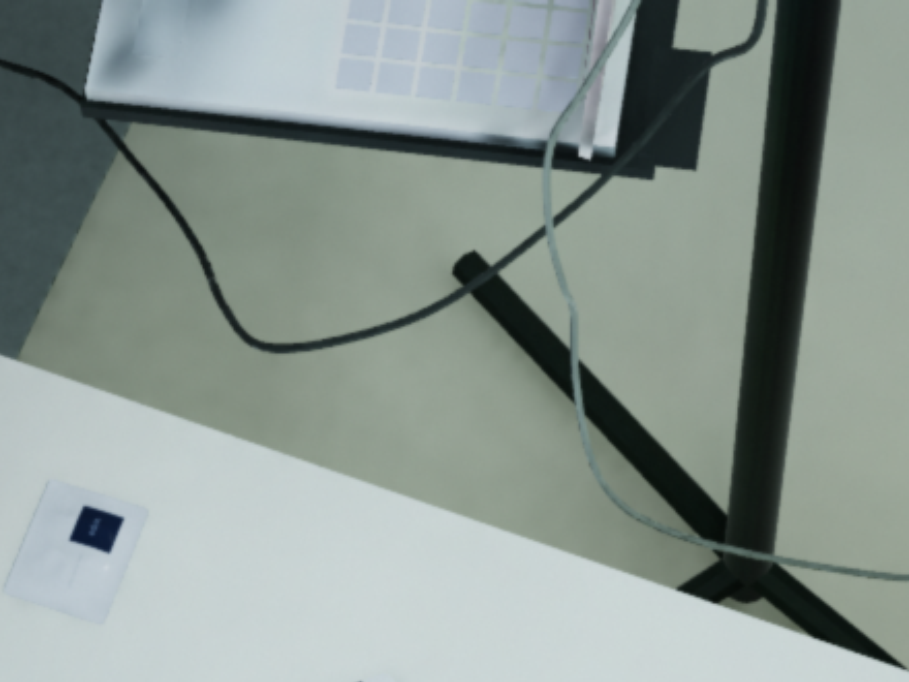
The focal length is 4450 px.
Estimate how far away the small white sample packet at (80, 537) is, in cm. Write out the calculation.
Physical size ≈ 6.3 cm
Endpoints: (52, 609), (99, 492)
Size in pixels = sqrt((99 - 52)^2 + (609 - 492)^2) = 126 px
Depth = focal length * physical size / size in pixels = 4450 * 6.3 / 126 = 222.5 cm
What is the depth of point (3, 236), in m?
3.041
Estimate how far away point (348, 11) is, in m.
2.096
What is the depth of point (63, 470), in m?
2.144
